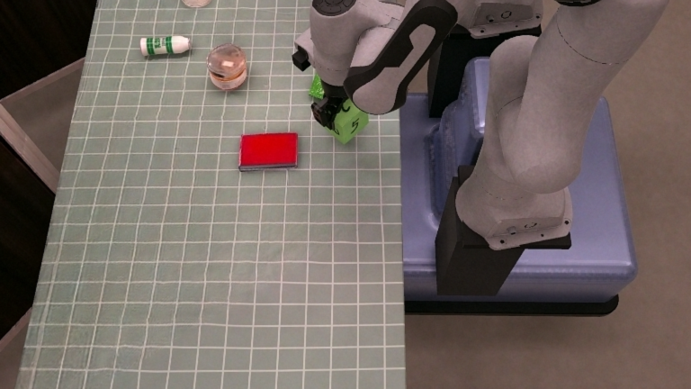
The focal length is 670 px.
(1) Which is closer to where the photo was taken from, point (601, 127) or point (383, 268)? Answer in JSON.
Solution: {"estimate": "point (383, 268)"}
(2) Depth estimate for the clear jar @ (228, 83), please. Use metres. Roughly is fine. Answer in JSON.
Solution: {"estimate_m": 1.4}
(3) Could you tell me how far apart the clear jar @ (228, 83) and point (601, 127) really are in metres? Roughly is fine. Answer in JSON.
Solution: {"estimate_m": 1.0}
(4) point (154, 318) further from lens than point (272, 100)
Answer in JSON.
Solution: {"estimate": false}
(5) Of point (260, 22) and point (208, 226), which lies nearer to the camera? Answer in JSON.
Solution: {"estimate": "point (208, 226)"}
(6) Point (208, 226) from point (154, 318), distance in metres? Roughly is fine. Answer in JSON.
Solution: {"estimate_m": 0.2}
